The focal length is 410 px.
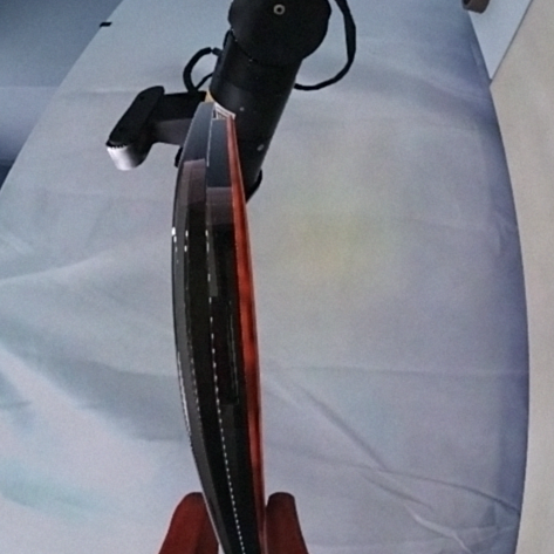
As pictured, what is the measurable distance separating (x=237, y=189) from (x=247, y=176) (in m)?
0.234

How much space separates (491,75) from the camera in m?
0.691

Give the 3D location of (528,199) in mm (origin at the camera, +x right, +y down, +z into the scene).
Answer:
(403, -113, 560)

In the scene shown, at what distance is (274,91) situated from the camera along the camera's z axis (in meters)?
0.242

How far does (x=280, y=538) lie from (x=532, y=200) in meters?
0.638

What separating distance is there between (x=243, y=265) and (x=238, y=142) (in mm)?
223

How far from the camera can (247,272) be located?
69mm

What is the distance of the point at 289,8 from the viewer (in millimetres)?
188

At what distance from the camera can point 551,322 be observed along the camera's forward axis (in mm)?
471

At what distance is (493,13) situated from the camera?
0.656 meters

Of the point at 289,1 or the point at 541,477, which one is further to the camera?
the point at 541,477

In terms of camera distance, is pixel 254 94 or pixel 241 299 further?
pixel 254 94

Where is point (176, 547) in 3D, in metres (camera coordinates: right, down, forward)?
(-0.023, 0.064, 0.080)

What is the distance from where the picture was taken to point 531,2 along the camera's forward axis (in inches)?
19.92

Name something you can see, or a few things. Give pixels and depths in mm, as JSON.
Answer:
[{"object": "dark lid", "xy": [230, 444], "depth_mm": 77}]

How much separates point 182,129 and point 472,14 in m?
0.912

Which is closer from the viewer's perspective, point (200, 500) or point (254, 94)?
point (200, 500)

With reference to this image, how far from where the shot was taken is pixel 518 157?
59.8 centimetres
